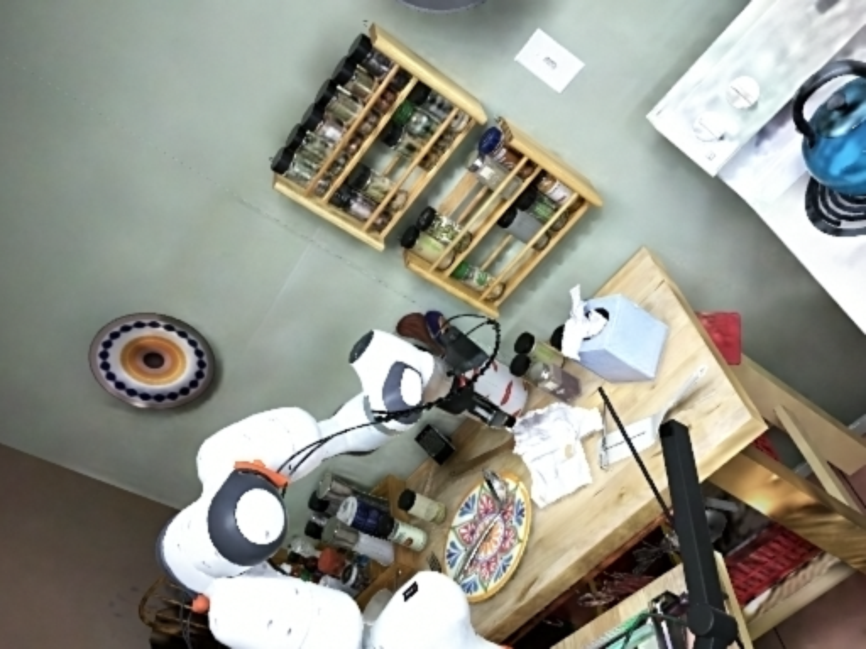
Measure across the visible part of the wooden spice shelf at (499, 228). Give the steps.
Physical span ≈ 32.9 cm
Edge pixels: (453, 293), (553, 154)
Span in pixels = √((553 - 453)² + (293 - 154)²) = 171 px
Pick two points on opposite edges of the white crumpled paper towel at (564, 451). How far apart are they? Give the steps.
Physical span ≈ 16.4 cm
Edge pixels: (546, 407), (578, 486)
Span in pixels = √((578 - 546)² + (486 - 407)²) = 85 px
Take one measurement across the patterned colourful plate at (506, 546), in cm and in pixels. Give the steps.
Physical span ≈ 24.4 cm
Edge pixels: (479, 601), (522, 481)
Span in pixels = √((522 - 479)² + (601 - 481)²) = 127 px
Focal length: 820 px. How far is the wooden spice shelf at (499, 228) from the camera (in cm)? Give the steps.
Distance from the camera = focal length · physical span / span in pixels = 820 · 32.9 / 171 = 157.8 cm
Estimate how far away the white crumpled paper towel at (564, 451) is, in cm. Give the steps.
Distance from the camera = focal length · physical span / span in pixels = 820 · 16.4 / 85 = 158.2 cm
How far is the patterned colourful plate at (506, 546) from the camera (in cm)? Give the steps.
Distance from the camera = focal length · physical span / span in pixels = 820 · 24.4 / 127 = 157.5 cm
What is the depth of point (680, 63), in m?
1.489
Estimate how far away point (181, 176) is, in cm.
150.8
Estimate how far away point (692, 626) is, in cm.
69.2
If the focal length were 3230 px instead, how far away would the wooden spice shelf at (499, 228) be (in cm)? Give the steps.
Distance from the camera = focal length · physical span / span in pixels = 3230 · 32.9 / 171 = 621.4 cm
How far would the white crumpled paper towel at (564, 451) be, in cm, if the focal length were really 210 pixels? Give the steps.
Distance from the camera = focal length · physical span / span in pixels = 210 · 16.4 / 85 = 40.5 cm
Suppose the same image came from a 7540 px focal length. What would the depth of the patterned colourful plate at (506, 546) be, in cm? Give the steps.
Distance from the camera = focal length · physical span / span in pixels = 7540 · 24.4 / 127 = 1448.6 cm
